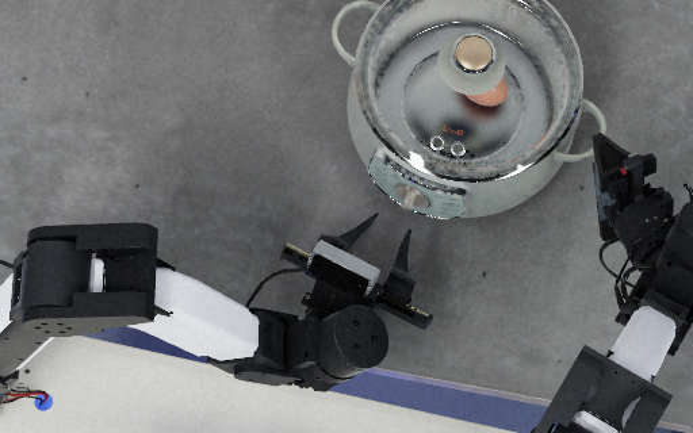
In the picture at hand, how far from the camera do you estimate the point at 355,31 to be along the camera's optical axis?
7.167 feet

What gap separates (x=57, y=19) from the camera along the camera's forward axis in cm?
218.1

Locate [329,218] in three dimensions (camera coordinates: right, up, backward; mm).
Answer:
(-18, -2, -2116)

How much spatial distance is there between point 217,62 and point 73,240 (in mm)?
501

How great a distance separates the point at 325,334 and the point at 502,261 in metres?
0.327

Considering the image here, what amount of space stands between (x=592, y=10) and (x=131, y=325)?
73.0 centimetres

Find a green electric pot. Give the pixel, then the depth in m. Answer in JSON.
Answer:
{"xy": [414, 190], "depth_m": 2.017}

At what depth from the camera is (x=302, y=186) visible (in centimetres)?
212.7

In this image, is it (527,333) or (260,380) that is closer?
(260,380)

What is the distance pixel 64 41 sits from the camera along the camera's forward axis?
2173mm

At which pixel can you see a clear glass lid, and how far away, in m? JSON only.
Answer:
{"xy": [428, 98], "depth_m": 1.990}

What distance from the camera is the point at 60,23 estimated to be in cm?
218.0

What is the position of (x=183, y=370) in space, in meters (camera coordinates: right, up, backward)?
(-0.172, -0.162, -2.058)

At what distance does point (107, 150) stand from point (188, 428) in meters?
0.324

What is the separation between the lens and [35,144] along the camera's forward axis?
2135 millimetres

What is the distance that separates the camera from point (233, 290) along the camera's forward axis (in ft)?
6.853

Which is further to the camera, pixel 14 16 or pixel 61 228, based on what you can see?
pixel 14 16

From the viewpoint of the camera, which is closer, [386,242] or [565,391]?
[565,391]

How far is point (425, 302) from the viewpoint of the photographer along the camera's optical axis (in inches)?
82.25
